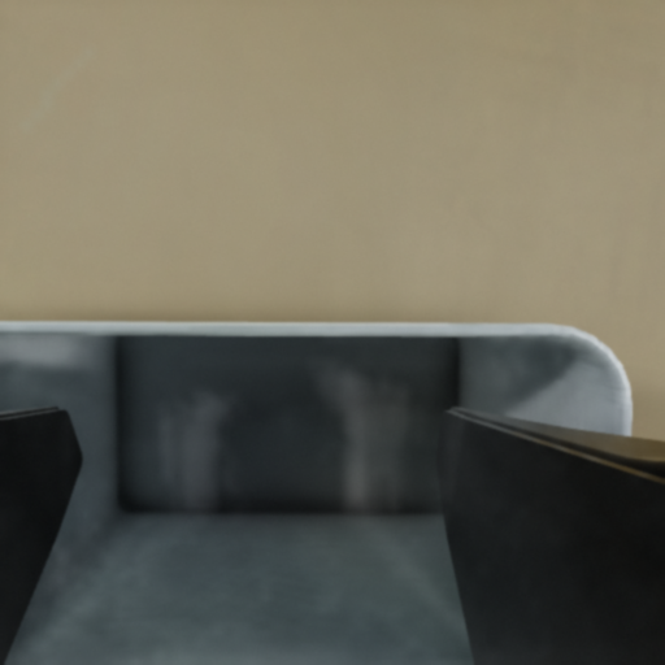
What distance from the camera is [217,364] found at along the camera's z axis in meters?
0.173

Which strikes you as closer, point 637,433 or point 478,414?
point 478,414

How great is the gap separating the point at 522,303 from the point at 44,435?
12.5cm

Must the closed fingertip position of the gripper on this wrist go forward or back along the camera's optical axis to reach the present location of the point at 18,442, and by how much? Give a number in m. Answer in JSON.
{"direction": "back", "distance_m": 0.020}

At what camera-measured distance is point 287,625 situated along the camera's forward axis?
122 mm

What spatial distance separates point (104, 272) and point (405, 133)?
84 millimetres

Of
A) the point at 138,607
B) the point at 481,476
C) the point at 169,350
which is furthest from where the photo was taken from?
the point at 169,350

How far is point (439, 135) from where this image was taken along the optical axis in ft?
0.601

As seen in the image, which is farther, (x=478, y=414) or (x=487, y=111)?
(x=487, y=111)

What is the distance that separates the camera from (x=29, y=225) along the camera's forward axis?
0.184m

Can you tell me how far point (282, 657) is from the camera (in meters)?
0.112

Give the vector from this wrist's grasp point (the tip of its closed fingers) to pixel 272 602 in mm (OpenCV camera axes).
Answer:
(0, 33, 19)

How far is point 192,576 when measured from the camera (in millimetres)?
141

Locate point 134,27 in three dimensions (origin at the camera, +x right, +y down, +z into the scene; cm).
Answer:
(-5.0, -7.7, 18.2)

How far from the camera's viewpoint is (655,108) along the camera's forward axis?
18.3 cm

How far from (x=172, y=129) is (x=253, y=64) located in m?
0.026

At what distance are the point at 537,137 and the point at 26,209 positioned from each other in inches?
5.16

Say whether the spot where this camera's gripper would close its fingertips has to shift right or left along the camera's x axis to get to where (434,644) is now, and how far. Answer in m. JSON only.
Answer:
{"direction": "right", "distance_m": 0.027}

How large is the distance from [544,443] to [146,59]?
0.159 m

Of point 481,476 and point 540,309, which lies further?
point 540,309

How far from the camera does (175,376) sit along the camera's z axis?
0.570ft

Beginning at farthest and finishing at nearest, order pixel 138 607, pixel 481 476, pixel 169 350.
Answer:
pixel 169 350 > pixel 138 607 > pixel 481 476

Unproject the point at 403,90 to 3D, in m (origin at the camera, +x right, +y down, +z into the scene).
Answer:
(0.018, -0.061, 0.183)

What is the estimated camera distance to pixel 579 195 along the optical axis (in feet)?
0.604

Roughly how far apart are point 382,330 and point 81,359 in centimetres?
9.2

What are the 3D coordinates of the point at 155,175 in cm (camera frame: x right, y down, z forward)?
(-4.5, -4.0, 18.4)

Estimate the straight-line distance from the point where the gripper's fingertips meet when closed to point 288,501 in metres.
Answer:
0.069
